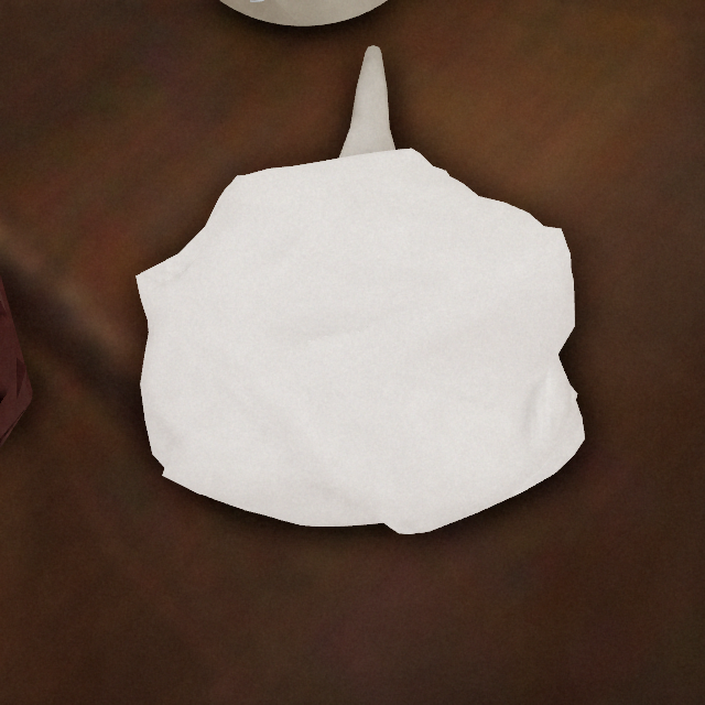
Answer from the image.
How far off is the spot at pixel (490, 225) from whoever took this picture? Reply in plain English.

In this image, the depth of the spot at pixel (490, 225) is roughly 2.9 inches.

how far between the spot at pixel (272, 234) and the spot at pixel (167, 446)
Reply in plain English.

As the crow flies, the spot at pixel (272, 234) to the spot at pixel (167, 446) is 0.9 inches.

At what distance from the camera does the spot at pixel (258, 396) appear? Reply in plain English.

Along the camera's viewing axis, the spot at pixel (258, 396) is 2.8 inches out.

How far away from the viewer does the spot at pixel (272, 234) sit? Reply in plain English.

The image puts the spot at pixel (272, 234) at a depth of 2.8 inches.

What's the z-distance of the spot at pixel (167, 446) from the camera? Reply in plain English.

From the viewpoint of this photo, the spot at pixel (167, 446) is 3.0 inches away.

Tell me the distance between the spot at pixel (258, 396) and the spot at pixel (427, 512). Reply in plain English.

A string stretched from the spot at pixel (258, 396) to the spot at pixel (427, 512) would measure 0.7 inches.

